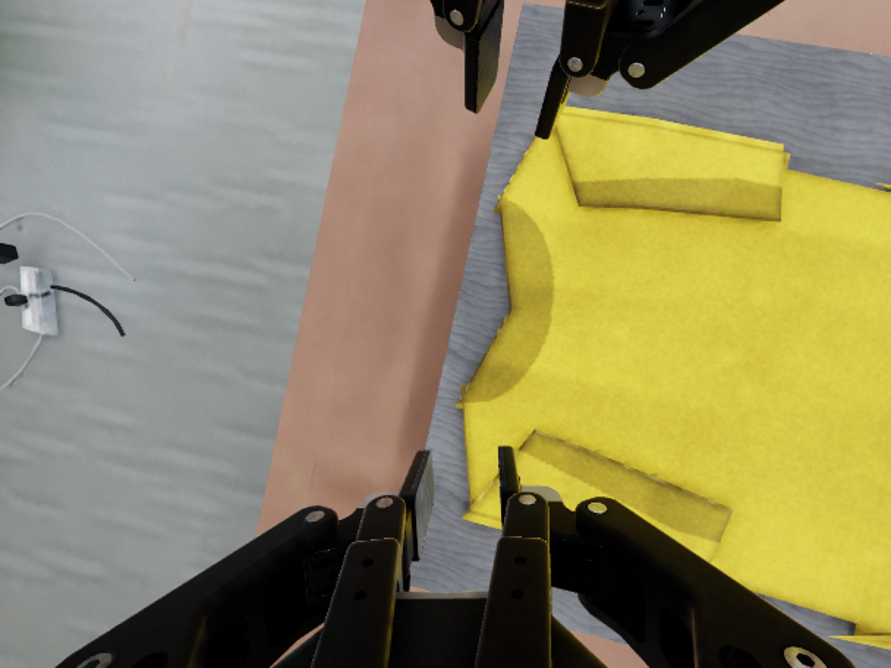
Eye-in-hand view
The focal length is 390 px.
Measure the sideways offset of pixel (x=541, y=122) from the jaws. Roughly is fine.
3 cm right
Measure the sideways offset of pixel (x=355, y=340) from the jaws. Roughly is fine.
10 cm left
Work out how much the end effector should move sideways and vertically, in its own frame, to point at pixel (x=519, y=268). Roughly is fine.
3 cm right / 8 cm up
